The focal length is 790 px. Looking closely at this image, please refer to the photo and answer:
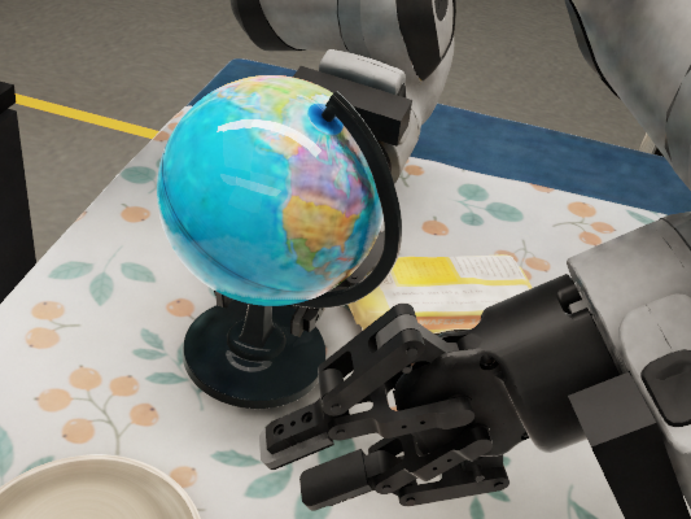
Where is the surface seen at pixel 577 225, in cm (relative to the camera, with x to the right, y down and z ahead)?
(22.6, -3.4, 78.2)

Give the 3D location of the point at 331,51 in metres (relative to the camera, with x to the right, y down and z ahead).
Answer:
(-0.011, -0.157, 0.600)

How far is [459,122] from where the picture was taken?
0.914m

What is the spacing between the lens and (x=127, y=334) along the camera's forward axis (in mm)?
583

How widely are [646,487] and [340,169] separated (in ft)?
0.719

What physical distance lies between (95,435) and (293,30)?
0.350m

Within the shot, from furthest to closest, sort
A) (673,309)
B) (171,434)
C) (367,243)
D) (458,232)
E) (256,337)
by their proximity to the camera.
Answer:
1. (458,232)
2. (256,337)
3. (171,434)
4. (367,243)
5. (673,309)

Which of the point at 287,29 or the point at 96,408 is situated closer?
the point at 96,408

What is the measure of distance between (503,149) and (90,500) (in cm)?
59.0

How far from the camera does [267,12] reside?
0.642 metres

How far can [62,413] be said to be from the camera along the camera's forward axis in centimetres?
52.0

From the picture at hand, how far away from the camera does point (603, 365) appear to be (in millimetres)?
345

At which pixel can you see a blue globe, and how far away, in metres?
(254, 183), 0.422 metres

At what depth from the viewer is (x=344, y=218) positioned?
44.1cm

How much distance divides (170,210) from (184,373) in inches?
6.18

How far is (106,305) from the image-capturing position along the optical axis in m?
0.603

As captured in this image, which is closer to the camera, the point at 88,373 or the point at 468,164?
the point at 88,373

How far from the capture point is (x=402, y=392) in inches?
15.02
